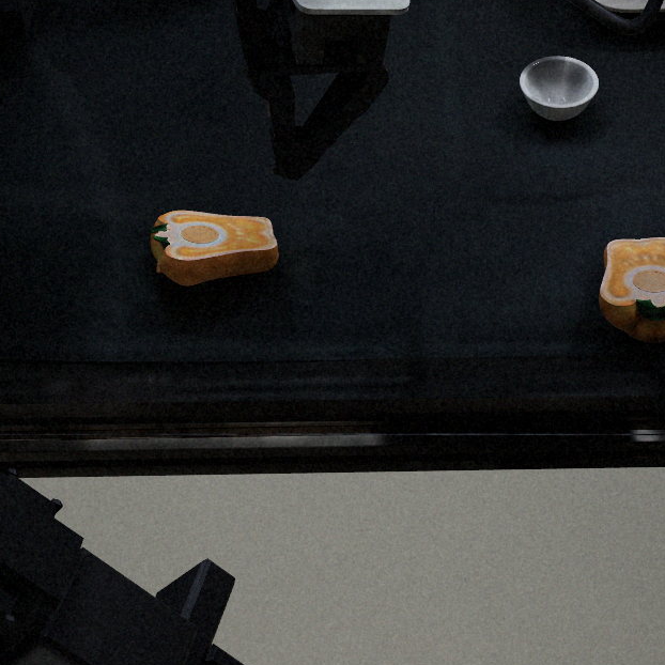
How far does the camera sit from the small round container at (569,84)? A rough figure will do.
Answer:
88 cm
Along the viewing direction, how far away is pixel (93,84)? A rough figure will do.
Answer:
90 cm
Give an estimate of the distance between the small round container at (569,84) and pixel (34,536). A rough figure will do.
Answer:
52 cm
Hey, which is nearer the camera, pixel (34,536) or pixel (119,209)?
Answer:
Pixel (34,536)
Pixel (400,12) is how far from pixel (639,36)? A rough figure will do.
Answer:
31 cm
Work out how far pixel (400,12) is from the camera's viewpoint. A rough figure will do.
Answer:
64 cm
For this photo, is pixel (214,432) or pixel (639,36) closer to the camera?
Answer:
Pixel (214,432)
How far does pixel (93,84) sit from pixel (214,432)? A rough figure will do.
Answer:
23 cm
